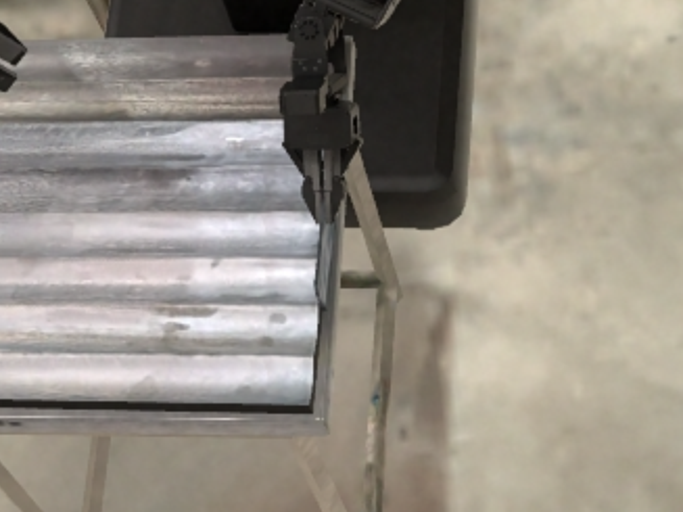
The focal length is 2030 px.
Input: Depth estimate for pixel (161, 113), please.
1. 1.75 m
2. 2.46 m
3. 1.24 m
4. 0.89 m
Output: 2.
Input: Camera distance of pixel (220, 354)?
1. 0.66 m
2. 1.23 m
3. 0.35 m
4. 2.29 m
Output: 4.
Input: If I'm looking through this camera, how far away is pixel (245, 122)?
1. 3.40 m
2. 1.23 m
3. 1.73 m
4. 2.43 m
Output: 4.
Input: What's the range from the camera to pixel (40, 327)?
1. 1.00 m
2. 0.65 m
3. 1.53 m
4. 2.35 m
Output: 4.
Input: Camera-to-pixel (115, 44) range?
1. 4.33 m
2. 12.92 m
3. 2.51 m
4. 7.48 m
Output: 3.
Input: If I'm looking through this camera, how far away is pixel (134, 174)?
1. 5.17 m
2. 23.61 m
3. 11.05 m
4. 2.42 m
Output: 4.
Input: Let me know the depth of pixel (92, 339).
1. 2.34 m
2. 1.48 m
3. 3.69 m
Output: 1.
